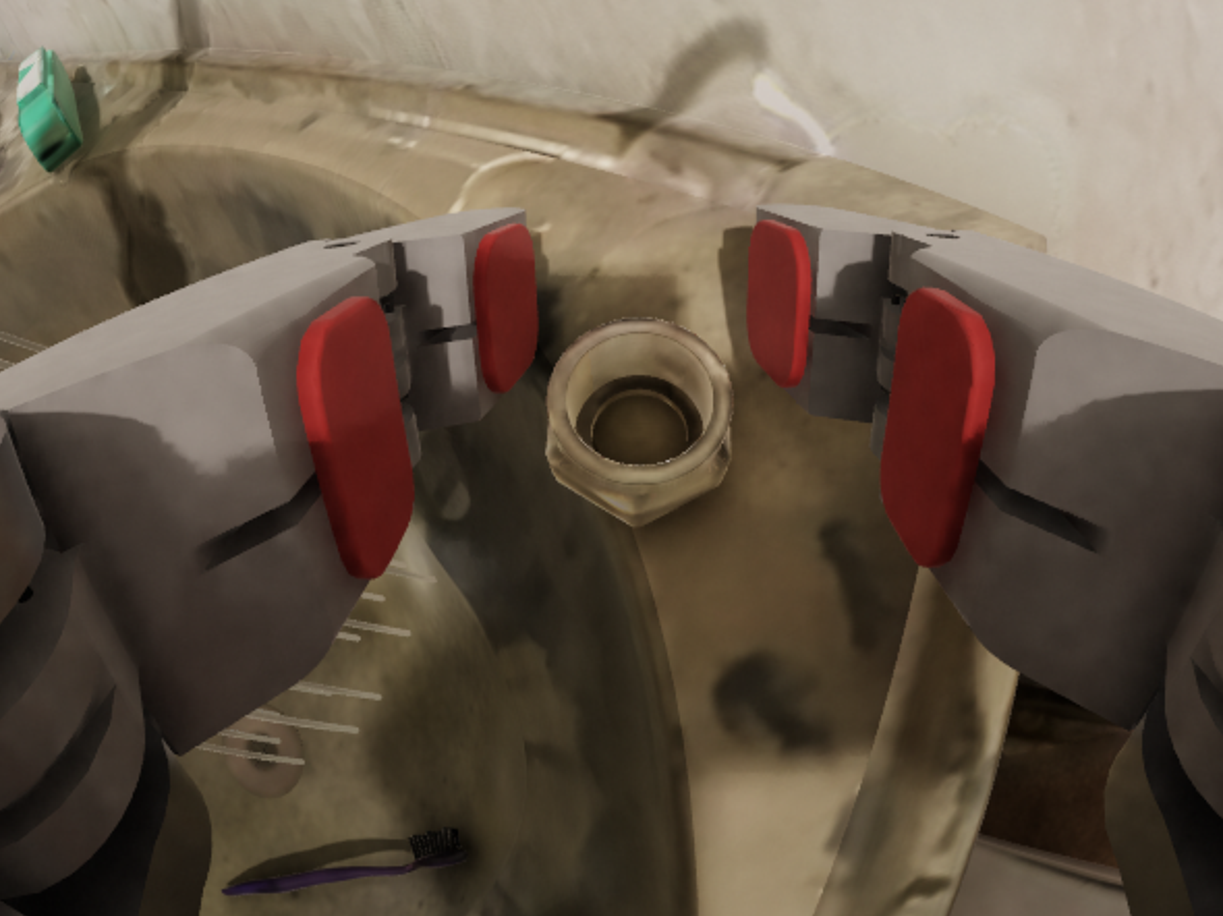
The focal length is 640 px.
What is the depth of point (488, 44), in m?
0.182
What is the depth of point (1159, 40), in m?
0.103
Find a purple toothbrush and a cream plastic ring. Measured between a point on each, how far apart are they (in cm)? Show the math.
Purple toothbrush: pixel (425, 848), depth: about 24.6 cm
Cream plastic ring: pixel (579, 396), depth: about 14.4 cm
Offset in the image plane: about 25.4 cm
Depth offset = 24.6 - 14.4 = 10.2 cm
Straight-line distance = sqrt(offset in the image plane^2 + depth offset^2) = sqrt(25.4^2 + 10.2^2) = 27.4 cm
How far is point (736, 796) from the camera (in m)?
0.113
